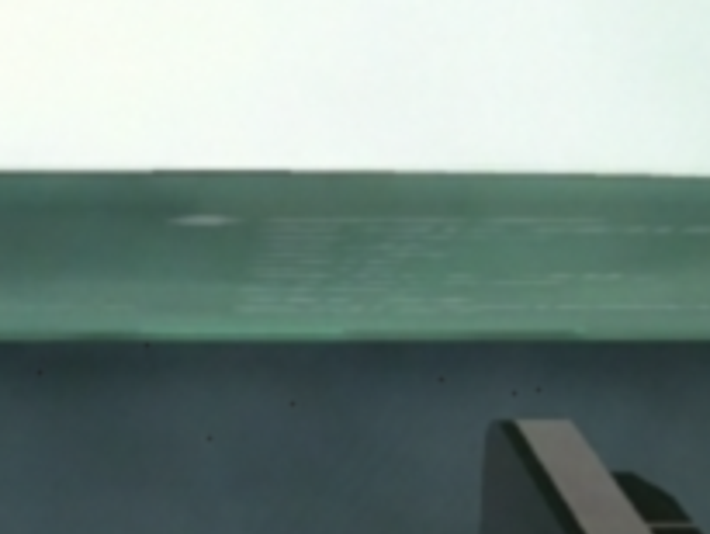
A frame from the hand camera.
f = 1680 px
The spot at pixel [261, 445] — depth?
Close to 21.7 centimeters.
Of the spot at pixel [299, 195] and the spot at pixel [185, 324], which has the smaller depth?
The spot at pixel [299, 195], by the look of it.
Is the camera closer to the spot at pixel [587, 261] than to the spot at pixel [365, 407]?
yes
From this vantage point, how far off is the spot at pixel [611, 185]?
13.6 centimeters from the camera.
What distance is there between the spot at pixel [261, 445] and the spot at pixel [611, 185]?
It's about 9.2 centimeters.
